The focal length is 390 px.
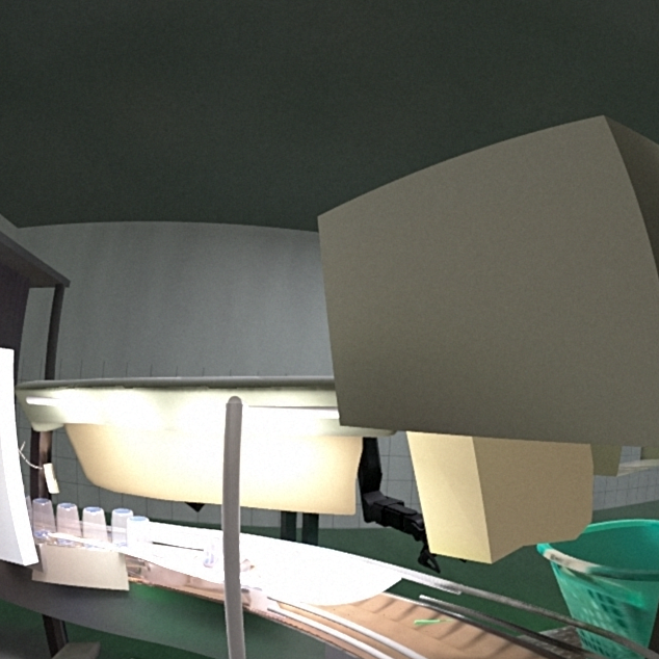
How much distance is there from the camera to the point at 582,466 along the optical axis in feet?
1.461

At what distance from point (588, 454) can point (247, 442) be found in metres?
0.525

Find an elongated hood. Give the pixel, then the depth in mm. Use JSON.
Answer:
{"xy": [168, 416], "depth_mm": 509}

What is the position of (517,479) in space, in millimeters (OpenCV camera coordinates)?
(239, 187, 428)

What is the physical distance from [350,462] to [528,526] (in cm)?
28.4

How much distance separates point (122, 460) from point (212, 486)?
0.199m

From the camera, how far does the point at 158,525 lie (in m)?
0.755

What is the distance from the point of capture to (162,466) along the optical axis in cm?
64.0

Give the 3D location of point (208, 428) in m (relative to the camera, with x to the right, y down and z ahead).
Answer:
(-0.170, 0.132, 0.510)

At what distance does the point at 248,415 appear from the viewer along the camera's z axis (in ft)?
1.639

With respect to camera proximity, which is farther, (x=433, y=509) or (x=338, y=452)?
(x=338, y=452)

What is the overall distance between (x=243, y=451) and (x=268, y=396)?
16.7 centimetres

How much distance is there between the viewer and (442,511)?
1.490ft

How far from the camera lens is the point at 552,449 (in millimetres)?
443

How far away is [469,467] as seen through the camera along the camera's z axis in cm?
43.2

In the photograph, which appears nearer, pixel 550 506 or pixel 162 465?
pixel 550 506

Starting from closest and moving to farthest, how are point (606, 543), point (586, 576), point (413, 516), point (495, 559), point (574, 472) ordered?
point (495, 559)
point (574, 472)
point (586, 576)
point (606, 543)
point (413, 516)

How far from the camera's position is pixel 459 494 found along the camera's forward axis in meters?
0.438
